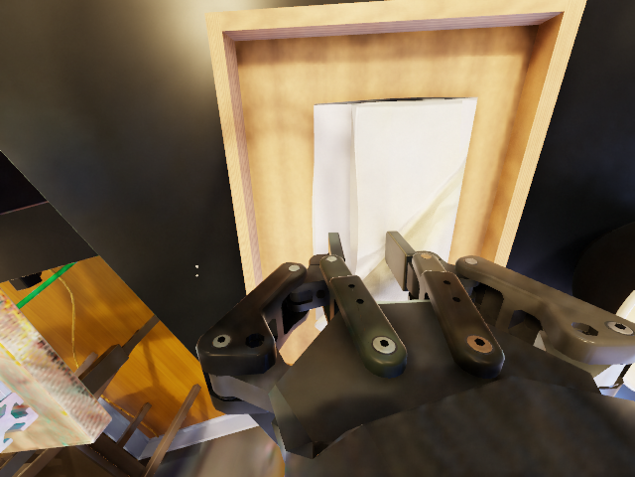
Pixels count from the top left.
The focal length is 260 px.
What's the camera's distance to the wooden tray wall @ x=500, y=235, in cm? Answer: That's 16.4 cm.
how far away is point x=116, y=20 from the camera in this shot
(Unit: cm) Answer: It's roughly 15.9 cm from the lens.
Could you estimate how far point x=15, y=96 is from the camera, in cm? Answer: That's 18.3 cm.
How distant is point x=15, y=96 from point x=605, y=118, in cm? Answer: That's roughly 38.7 cm.
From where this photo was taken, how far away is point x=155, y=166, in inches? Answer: Close to 7.6 in.
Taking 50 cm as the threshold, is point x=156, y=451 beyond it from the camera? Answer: Yes
